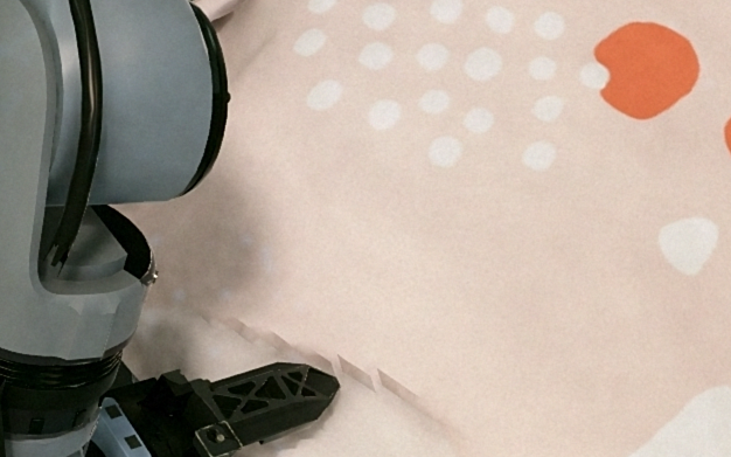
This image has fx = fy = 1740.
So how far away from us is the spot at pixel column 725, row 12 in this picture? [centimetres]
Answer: Looks like 76.7 cm.
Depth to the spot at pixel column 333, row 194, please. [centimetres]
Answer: About 72.9 cm.
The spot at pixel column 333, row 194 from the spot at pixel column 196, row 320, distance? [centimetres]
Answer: Roughly 7.8 cm in a straight line.
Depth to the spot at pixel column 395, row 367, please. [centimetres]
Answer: That's 71.4 cm.
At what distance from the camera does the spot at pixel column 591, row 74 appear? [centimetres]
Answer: Estimated at 74.8 cm.
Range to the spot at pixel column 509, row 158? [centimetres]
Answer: About 73.3 cm from the camera.
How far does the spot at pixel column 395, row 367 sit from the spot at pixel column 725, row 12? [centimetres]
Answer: They're about 21.9 cm apart.
